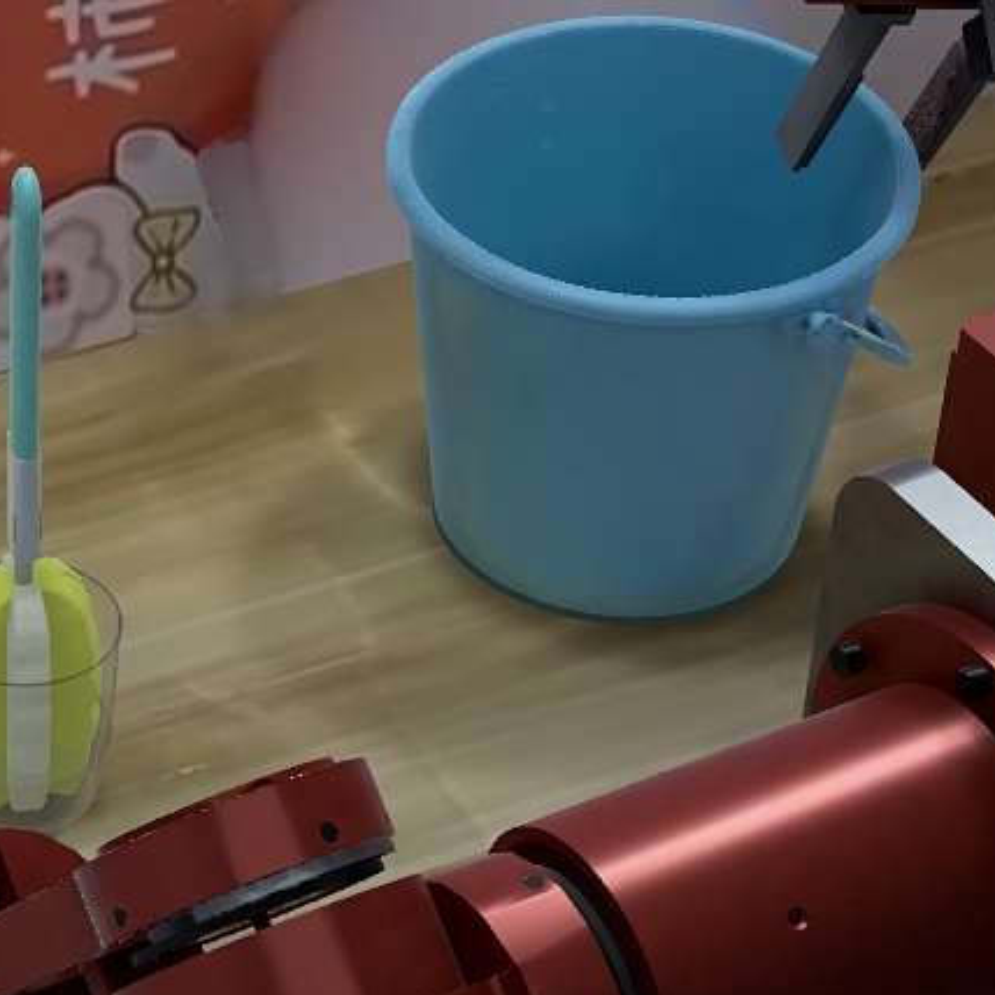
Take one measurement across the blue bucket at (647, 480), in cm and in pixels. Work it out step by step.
Actual size ≈ 24.4 cm
Edges: (632, 16), (713, 613)
Size in the image = sqrt((713 - 632)^2 + (613 - 16)^2) = 602 px
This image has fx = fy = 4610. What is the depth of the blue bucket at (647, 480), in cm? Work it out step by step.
Depth = focal length * actual size / size in the image = 4610 * 24.4 / 602 = 186.9 cm
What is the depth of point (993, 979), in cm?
111.3
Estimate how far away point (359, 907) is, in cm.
105.3
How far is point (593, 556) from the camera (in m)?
1.825
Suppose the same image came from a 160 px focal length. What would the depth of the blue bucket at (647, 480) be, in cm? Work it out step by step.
Depth = focal length * actual size / size in the image = 160 * 24.4 / 602 = 6.5 cm
